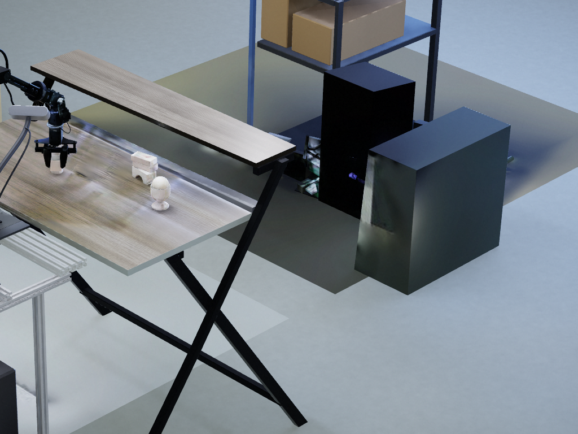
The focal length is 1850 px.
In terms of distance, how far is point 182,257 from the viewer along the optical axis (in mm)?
4299

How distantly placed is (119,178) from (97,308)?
0.86m

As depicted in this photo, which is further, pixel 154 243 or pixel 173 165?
pixel 173 165

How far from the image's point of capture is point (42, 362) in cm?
422.8

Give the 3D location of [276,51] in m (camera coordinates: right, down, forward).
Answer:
(-0.041, -0.539, 6.030)

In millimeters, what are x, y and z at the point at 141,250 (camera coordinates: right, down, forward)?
(-340, 77, 4253)

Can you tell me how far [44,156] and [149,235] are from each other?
0.36 m

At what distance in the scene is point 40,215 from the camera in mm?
4388

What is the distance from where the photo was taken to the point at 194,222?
4.38 m

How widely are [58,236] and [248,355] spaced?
0.61 m

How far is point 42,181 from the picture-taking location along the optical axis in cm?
453.9

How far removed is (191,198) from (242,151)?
178 millimetres

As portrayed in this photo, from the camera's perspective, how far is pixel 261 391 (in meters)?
4.84

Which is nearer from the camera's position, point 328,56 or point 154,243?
point 154,243

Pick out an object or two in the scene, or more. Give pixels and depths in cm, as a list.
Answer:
- flat block [147, 159]: 452.9 cm
- egg cup [161, 204]: 443.0 cm

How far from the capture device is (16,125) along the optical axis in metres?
4.82

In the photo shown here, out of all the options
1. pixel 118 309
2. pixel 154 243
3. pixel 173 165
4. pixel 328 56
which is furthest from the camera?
pixel 328 56

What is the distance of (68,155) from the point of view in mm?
4669
